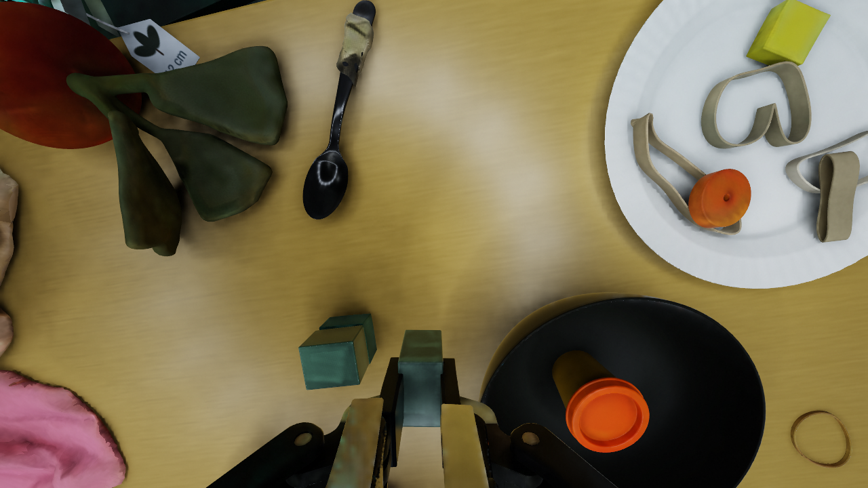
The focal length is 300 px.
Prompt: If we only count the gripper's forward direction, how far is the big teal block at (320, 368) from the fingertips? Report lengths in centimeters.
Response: ~5.4 centimeters

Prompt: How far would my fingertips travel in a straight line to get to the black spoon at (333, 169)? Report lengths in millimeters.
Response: ~165 millimeters

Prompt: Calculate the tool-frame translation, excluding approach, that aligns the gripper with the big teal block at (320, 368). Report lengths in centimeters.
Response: left 7.0 centimeters / down 2.9 centimeters

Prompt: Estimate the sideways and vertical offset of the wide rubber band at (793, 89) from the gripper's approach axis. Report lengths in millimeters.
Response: right 250 millimeters / up 155 millimeters

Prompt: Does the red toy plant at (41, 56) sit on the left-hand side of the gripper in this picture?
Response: yes

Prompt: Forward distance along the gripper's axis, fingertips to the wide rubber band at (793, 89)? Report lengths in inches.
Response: ~3.5 inches

